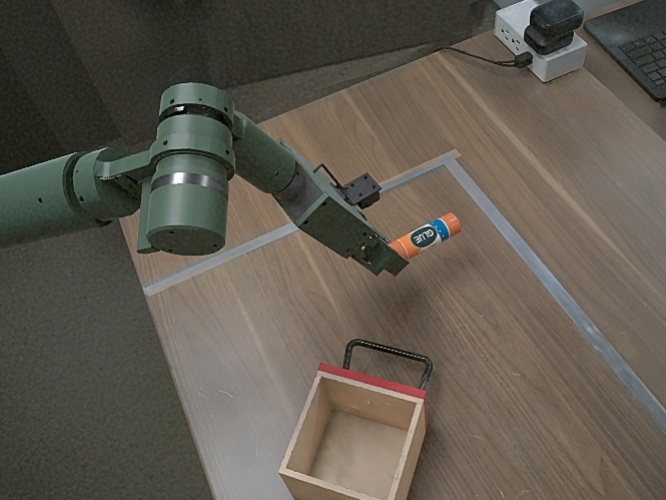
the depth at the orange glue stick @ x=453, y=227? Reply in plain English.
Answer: In this image, the depth of the orange glue stick @ x=453, y=227 is roughly 82.2 centimetres.
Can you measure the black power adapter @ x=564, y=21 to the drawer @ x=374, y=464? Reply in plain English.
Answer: The direct distance between the black power adapter @ x=564, y=21 and the drawer @ x=374, y=464 works out to 66.4 centimetres.
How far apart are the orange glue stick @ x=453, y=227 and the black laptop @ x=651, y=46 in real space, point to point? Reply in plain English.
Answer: As the crow flies, the orange glue stick @ x=453, y=227 to the black laptop @ x=651, y=46 is 57.4 centimetres.
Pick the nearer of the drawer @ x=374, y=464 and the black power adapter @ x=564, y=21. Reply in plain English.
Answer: The nearer to the camera, of the drawer @ x=374, y=464 and the black power adapter @ x=564, y=21, is the drawer.
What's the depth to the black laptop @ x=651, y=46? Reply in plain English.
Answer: The estimated depth of the black laptop @ x=651, y=46 from the camera is 112.9 centimetres.
